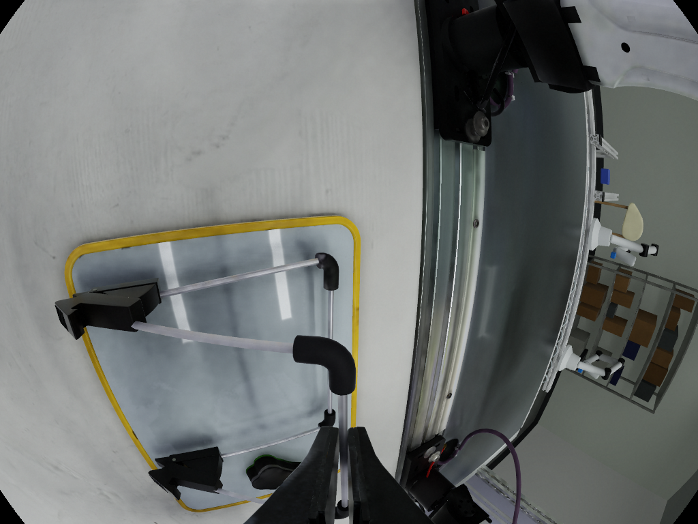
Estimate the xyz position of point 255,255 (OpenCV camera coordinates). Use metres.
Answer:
(-0.061, -0.004, 0.180)

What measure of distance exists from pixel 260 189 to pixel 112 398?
19.2 centimetres

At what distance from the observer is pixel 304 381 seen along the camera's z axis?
22.5 cm

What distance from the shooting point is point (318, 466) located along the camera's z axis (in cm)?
9.5

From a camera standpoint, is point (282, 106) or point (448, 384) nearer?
point (282, 106)

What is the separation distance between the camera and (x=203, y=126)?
0.15 metres

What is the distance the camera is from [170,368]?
0.17 meters

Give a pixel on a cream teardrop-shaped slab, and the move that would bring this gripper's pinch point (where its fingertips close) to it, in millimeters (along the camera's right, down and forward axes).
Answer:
(631, 226), offset (1671, -302, 971)

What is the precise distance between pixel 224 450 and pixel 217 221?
200 millimetres

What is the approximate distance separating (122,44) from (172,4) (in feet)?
0.14

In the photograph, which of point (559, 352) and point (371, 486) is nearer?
point (371, 486)

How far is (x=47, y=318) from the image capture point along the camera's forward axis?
11.5 cm

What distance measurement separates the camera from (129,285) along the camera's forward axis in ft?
0.41

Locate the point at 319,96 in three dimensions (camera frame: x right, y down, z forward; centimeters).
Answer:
(-2.1, -11.5, 17.7)

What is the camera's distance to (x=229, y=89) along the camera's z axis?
0.15 meters

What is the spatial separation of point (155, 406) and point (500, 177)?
407mm

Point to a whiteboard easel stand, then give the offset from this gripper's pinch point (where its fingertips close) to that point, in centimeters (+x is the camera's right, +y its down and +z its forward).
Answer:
(204, 475), offset (-10.5, 6.5, 2.6)

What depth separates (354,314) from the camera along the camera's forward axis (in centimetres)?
23.1

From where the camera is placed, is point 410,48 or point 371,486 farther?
point 410,48
